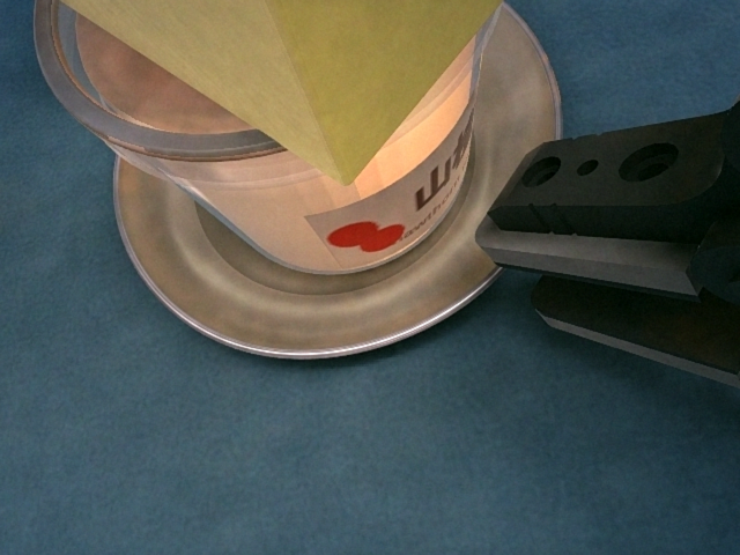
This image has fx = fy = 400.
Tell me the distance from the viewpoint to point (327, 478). Roughly 106 millimeters.
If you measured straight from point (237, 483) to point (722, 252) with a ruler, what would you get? Roughly 116 millimeters.
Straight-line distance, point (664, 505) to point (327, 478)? Roughly 81 millimeters.
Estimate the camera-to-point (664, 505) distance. Roughly 93 millimeters.
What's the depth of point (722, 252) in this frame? Roughly 39 millimeters.
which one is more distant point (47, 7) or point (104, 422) Point (104, 422).
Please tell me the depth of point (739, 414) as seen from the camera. Roughly 95 millimeters.
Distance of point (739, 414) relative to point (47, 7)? Roughly 168 millimeters.
